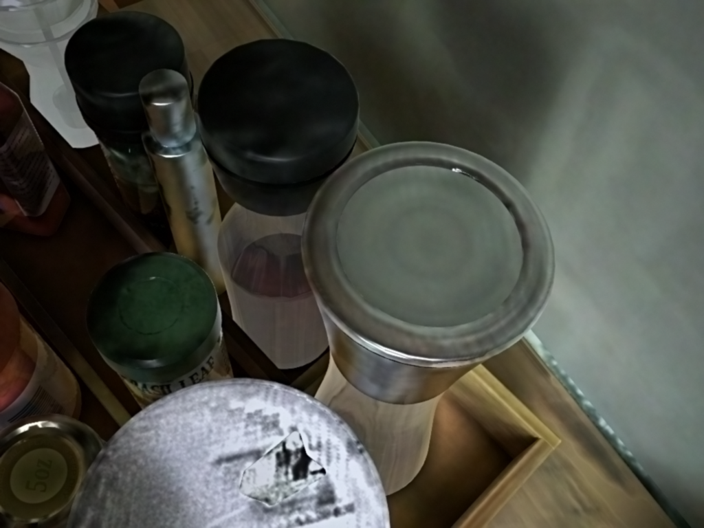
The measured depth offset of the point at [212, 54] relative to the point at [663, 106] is twenty-three centimetres.
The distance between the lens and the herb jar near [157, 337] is twenty-five centimetres.
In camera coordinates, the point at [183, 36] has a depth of forty-seven centimetres.
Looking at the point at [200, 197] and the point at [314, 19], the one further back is the point at [314, 19].
